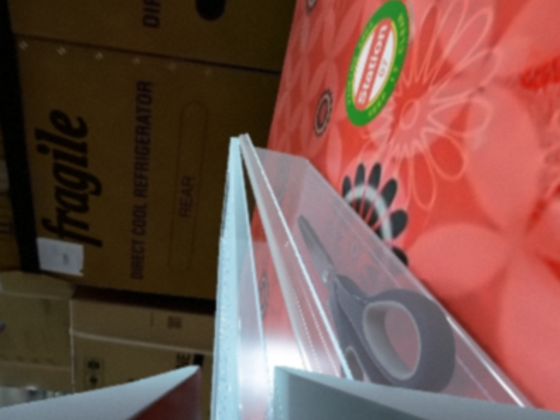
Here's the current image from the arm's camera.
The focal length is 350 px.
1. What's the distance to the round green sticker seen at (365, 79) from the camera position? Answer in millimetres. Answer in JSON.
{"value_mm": 238}
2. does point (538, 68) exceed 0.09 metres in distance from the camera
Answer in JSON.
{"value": true}
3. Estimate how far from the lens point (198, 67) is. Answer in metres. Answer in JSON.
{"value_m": 0.705}
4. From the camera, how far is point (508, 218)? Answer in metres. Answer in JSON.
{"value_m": 0.126}
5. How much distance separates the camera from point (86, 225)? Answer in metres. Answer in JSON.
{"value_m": 0.813}
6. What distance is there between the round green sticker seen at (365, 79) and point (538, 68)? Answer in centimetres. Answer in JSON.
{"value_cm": 12.5}
